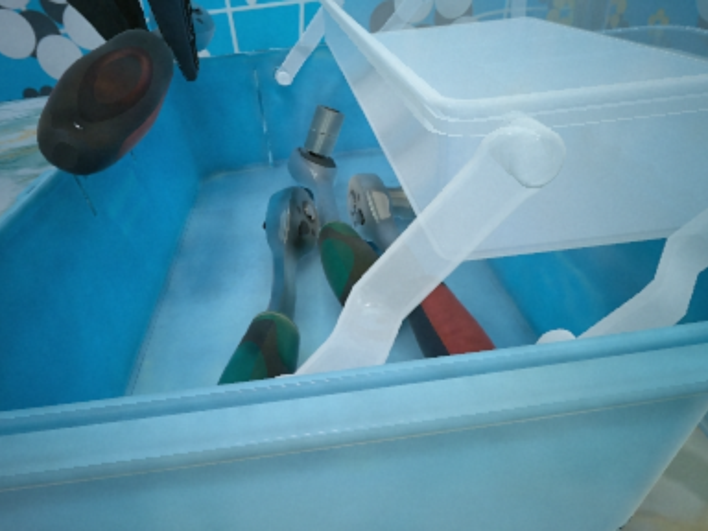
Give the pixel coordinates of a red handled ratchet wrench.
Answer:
[100,109]

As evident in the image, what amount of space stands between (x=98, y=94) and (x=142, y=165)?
3.62 inches

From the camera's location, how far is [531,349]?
6.3 centimetres

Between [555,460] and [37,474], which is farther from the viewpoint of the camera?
[555,460]

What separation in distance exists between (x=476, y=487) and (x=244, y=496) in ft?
0.132

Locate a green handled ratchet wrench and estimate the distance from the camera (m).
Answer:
(268,336), 0.134 m

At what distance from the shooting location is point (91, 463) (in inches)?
2.15

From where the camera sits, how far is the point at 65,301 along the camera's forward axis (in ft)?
0.412

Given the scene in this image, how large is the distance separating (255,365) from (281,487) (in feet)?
0.173

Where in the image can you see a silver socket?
(329, 129)

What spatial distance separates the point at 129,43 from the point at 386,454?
13.8cm

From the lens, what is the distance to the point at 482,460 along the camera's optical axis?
0.076m

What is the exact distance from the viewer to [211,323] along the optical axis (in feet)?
0.580

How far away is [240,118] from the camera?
0.943ft

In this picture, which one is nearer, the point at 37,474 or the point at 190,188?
the point at 37,474

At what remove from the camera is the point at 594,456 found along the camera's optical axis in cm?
8.1

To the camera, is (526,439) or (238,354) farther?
(238,354)

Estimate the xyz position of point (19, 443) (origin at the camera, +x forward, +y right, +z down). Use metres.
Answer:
(0.057, -0.043, 0.023)

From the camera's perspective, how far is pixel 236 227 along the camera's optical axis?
9.38 inches

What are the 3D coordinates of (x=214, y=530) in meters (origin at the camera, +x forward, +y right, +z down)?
(0.079, -0.024, 0.046)
